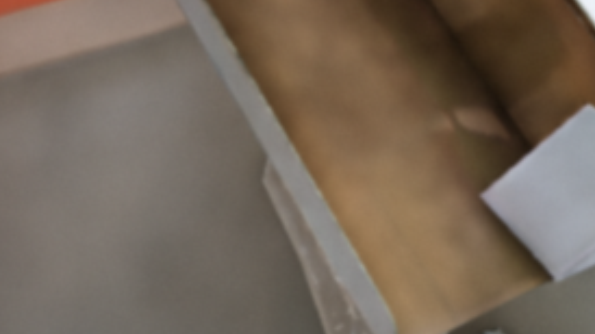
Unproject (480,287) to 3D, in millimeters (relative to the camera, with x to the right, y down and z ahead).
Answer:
(79, 52, 542)

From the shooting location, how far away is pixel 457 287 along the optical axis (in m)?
0.540

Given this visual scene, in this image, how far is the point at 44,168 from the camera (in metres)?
0.708

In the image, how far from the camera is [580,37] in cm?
55.5

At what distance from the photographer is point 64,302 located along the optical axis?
689 millimetres

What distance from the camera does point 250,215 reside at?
68.0cm

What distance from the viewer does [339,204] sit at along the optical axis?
0.544m

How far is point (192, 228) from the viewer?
2.246 feet

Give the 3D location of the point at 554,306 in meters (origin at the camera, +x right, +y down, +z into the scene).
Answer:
(0.130, 0.071, 0.642)

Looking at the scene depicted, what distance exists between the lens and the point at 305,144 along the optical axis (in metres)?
0.552

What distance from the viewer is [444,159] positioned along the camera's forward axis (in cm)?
56.5
